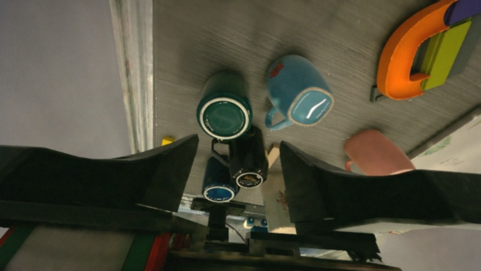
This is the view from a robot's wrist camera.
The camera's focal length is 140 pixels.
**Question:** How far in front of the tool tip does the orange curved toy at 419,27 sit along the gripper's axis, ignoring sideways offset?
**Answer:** 6.4 inches.

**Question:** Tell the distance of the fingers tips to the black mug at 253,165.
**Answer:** 4.2 inches.

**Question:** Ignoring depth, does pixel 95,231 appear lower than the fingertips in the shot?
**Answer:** Yes.

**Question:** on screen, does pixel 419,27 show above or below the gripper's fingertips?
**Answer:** Above.

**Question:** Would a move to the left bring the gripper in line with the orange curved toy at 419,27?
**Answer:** No.

